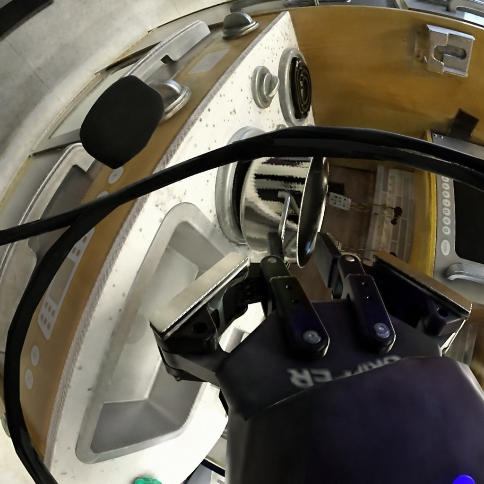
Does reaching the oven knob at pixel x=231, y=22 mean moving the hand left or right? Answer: Pretty sure it's left.
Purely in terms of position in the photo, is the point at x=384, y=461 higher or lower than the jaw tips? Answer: The point at x=384, y=461 is lower in the photo.
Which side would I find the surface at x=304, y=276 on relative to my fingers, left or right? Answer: Right, as far as I can tell.
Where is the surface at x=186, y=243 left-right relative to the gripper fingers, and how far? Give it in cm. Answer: I'd say 9.7 centimetres left.
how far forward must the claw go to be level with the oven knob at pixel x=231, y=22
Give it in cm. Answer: Close to 20.4 centimetres.
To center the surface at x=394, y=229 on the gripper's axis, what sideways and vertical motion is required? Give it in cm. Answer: The gripper should go 25.9 centimetres right and 9.1 centimetres down.
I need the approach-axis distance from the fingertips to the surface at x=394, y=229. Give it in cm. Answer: The surface at x=394, y=229: 26.1 centimetres.
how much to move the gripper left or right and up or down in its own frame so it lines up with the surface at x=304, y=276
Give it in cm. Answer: It's 8.0 centimetres right and 19.9 centimetres down.
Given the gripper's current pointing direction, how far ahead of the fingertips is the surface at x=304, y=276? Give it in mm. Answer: 262 millimetres along the approach axis.
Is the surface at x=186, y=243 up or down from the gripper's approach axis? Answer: In the gripper's frame, the vertical direction toward the surface at x=186, y=243 is down.
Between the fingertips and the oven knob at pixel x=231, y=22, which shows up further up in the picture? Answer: The oven knob at pixel x=231, y=22 is further up in the picture.
